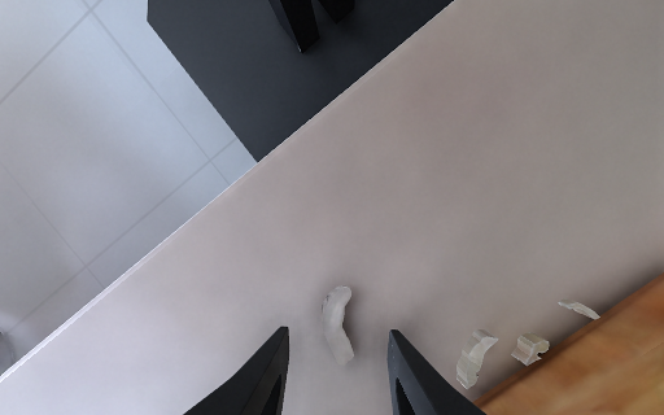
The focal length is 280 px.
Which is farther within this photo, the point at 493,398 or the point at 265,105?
the point at 265,105

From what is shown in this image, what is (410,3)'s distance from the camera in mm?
587

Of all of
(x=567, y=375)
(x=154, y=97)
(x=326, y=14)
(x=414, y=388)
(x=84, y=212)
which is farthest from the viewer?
(x=84, y=212)

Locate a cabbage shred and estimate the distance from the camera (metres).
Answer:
(339,336), 0.108 metres

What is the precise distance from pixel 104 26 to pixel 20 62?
323 mm

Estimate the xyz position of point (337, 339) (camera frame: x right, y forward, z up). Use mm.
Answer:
(2, 108, -51)

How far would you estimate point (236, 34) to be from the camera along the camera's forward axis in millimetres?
620

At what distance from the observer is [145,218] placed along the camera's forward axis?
954mm

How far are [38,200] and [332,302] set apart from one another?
134.6 centimetres

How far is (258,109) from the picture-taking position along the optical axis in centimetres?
63.5

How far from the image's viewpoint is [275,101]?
2.069 feet

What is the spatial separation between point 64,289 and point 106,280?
172 millimetres

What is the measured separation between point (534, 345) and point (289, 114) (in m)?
0.615

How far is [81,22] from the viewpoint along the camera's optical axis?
89.6 cm

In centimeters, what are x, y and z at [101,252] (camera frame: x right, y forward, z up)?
(-80.6, 98.0, -15.7)

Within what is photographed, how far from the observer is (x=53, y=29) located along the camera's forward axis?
2.969ft

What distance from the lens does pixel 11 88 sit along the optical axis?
0.938 metres
